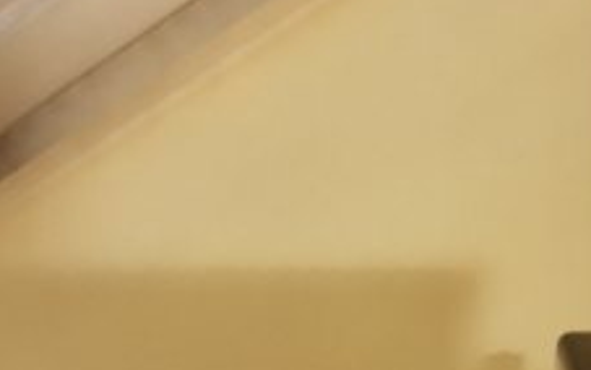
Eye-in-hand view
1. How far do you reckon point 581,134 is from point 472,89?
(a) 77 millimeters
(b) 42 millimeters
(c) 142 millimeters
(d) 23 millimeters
d
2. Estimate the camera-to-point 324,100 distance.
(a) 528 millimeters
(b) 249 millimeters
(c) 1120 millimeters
b
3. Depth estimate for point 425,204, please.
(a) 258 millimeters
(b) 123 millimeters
a
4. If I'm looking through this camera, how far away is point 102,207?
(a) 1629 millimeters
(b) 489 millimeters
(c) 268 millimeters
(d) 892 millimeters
c
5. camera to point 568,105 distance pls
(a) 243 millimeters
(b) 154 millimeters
a
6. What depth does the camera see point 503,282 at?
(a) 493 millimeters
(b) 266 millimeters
b
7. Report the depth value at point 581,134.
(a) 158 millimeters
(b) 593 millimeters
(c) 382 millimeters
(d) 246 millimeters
d
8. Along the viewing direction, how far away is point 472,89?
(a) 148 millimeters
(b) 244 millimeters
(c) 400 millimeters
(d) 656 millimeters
b
